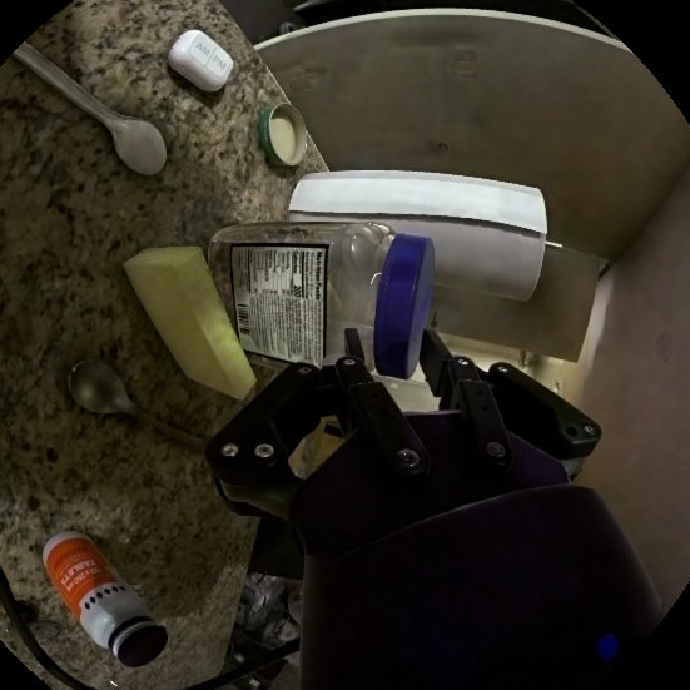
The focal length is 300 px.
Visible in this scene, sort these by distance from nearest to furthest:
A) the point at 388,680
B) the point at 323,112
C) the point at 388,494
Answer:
the point at 388,680
the point at 388,494
the point at 323,112

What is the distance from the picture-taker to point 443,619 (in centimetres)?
2.3

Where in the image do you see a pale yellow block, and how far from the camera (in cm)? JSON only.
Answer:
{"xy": [194, 331], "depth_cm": 16.6}

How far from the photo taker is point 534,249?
240 mm

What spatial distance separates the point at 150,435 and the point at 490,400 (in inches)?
9.48

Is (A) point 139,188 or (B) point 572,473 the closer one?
(B) point 572,473

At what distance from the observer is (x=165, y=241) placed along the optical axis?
0.606 ft

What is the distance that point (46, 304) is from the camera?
10.9 centimetres

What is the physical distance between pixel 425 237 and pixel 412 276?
43 mm

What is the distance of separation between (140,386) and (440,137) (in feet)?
5.91

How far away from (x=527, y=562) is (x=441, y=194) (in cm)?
30.7

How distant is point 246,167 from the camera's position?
0.24 metres

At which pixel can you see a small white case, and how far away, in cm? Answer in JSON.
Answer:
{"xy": [200, 64], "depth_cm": 13.2}

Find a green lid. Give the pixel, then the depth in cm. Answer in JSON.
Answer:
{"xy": [279, 119], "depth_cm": 25.9}

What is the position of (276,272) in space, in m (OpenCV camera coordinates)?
(-0.048, -0.051, 0.200)

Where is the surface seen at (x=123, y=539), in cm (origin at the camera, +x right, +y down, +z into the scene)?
(-19.0, 17.0, 16.8)

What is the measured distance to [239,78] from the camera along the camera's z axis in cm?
19.0

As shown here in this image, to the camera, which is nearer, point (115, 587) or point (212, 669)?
point (115, 587)

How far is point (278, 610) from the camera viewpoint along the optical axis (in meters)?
0.57

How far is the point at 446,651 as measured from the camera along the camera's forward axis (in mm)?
19

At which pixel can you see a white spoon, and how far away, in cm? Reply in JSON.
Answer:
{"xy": [137, 145], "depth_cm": 12.6}
